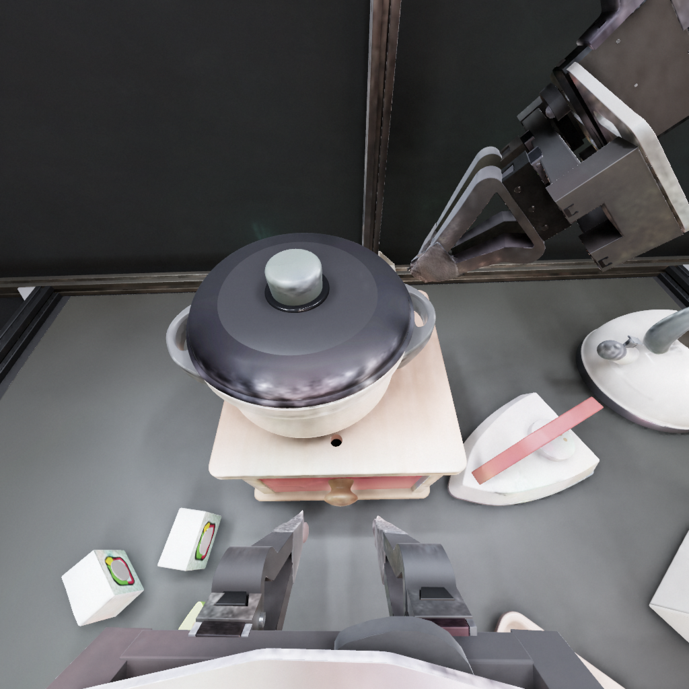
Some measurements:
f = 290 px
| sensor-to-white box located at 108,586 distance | 20 centimeters |
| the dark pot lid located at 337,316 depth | 14 centimeters |
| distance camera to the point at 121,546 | 24 centimeters |
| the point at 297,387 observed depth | 12 centimeters |
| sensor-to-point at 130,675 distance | 8 centimeters |
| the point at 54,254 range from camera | 38 centimeters |
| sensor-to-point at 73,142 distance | 28 centimeters |
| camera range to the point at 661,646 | 20 centimeters |
